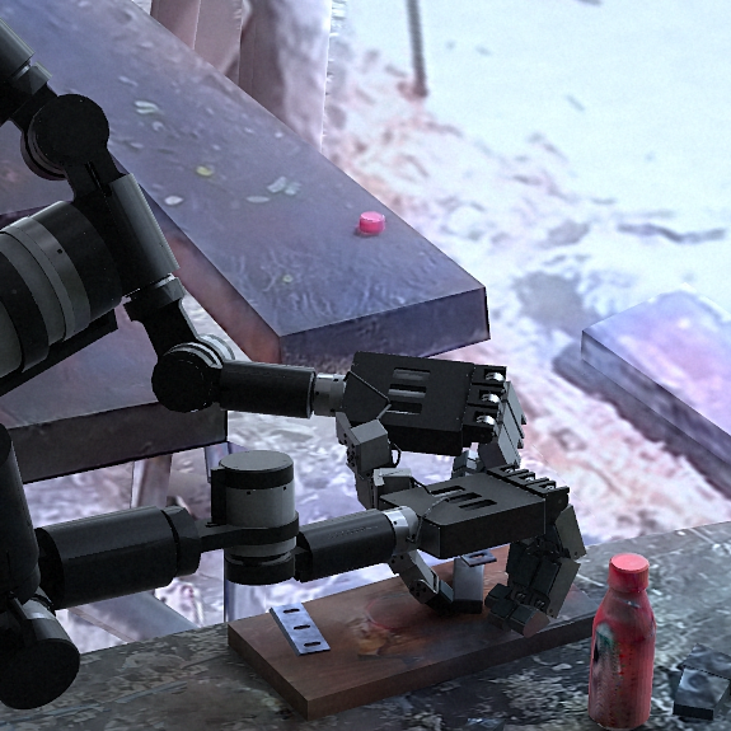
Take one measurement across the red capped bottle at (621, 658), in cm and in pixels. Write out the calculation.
Actual span ≈ 5.6 cm
Edges: (591, 657), (653, 661)
Span in pixels = √((653 − 591)² + (661 − 657)²) = 62 px
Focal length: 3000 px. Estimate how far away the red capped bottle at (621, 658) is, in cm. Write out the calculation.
Distance from the camera = focal length × actual span ÷ span in pixels = 3000 × 5.6 ÷ 62 = 271.0 cm
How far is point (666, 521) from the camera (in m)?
4.62
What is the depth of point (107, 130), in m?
2.96
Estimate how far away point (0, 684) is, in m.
2.40
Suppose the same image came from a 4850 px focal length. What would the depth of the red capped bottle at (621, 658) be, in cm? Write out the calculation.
Distance from the camera = focal length × actual span ÷ span in pixels = 4850 × 5.6 ÷ 62 = 438.1 cm
